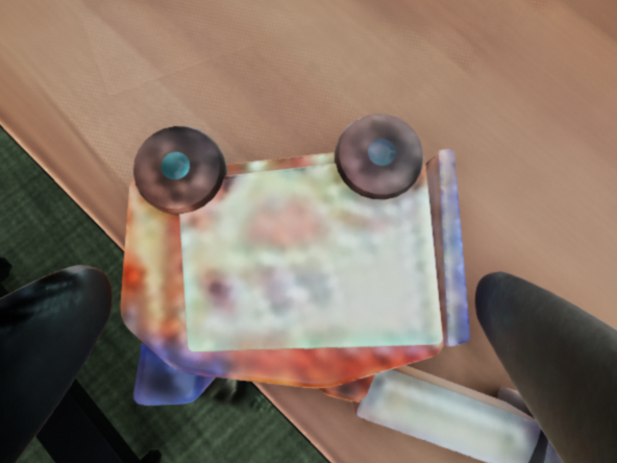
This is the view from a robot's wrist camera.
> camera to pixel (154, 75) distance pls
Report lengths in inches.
5.1 in
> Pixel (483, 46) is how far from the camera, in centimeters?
13.4 cm
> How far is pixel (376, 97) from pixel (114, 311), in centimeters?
58.3 cm
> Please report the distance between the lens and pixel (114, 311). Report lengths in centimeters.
55.8 cm
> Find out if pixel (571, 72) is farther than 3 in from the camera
yes
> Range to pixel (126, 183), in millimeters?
121 mm
